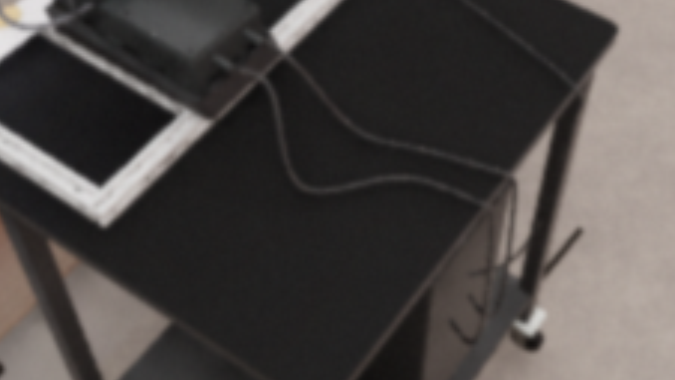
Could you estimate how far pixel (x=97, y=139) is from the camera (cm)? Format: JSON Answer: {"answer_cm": 104.7}
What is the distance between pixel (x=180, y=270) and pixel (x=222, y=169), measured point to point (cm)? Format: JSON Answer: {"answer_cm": 11.0}
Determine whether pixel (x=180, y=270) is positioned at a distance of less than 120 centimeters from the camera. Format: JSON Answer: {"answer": true}
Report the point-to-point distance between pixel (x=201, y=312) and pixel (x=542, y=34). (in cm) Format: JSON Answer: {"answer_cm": 44.6}
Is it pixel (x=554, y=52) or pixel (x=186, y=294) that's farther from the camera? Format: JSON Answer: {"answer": "pixel (x=554, y=52)"}
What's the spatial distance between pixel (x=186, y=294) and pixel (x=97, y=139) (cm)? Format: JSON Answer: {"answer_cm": 19.0}
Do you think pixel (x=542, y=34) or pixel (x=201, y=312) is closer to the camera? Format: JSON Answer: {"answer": "pixel (x=201, y=312)"}
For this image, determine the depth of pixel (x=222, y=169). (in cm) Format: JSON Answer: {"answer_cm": 102.5}
